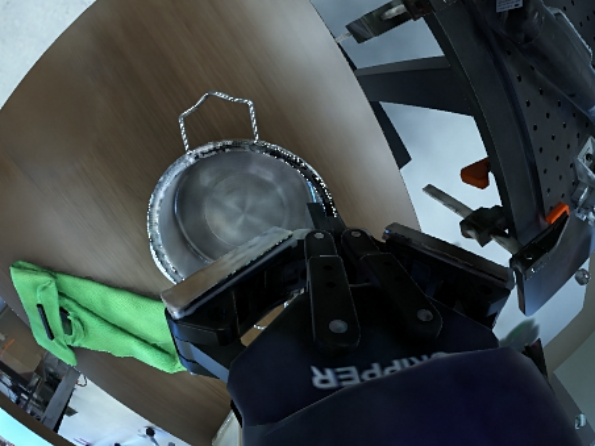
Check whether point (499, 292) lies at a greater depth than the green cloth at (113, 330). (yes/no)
No.

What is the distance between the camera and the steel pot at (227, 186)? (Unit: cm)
About 16.9 centimeters.

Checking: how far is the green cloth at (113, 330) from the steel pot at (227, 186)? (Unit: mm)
About 208 millimeters.

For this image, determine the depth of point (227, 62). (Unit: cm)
About 18.1 centimeters.

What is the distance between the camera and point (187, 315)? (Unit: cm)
About 8.2 centimeters.

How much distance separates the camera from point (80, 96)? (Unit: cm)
About 17.0 centimeters.

